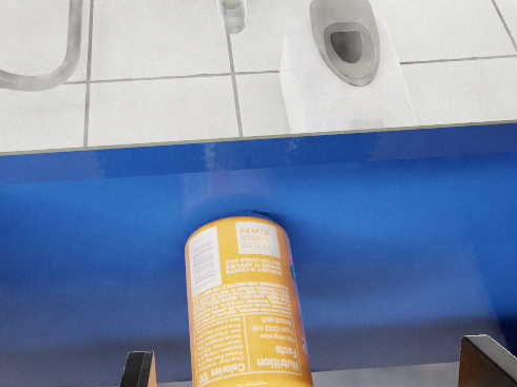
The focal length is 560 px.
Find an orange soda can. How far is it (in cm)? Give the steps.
Position in the image: (251, 287)
Edge pixels: (188, 326), (302, 319)
Size in the image = √((302 - 188)² + (326 - 319)²) = 114 px
Actual size ≈ 5.6 cm
Depth = focal length · actual size / size in the image = 560 · 5.6 / 114 = 27.5 cm
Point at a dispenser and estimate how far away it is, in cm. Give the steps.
Position in the image: (341, 25)
Edge pixels: (314, 43), (379, 43)
Size in the image = 379 - 314 = 65 px
Actual size ≈ 7.6 cm
Depth = focal length · actual size / size in the image = 560 · 7.6 / 65 = 65.5 cm
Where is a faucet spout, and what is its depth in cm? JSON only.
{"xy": [72, 55], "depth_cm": 69.1}
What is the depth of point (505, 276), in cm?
39.3
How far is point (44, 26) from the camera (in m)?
0.844
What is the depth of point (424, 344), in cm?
50.6
